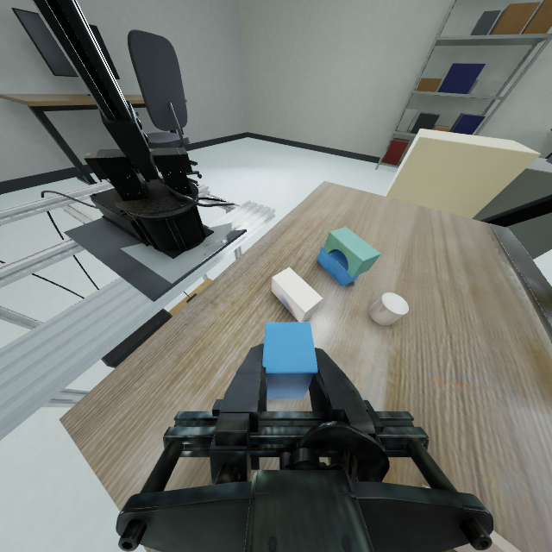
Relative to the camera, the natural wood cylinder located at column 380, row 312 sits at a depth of 18.6cm.
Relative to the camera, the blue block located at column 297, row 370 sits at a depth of 8.2cm.
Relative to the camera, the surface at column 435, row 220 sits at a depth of 37.0cm.
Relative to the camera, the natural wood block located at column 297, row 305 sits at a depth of 17.5cm.
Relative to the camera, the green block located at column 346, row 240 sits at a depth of 20.3cm.
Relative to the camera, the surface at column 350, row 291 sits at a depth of 22.7cm.
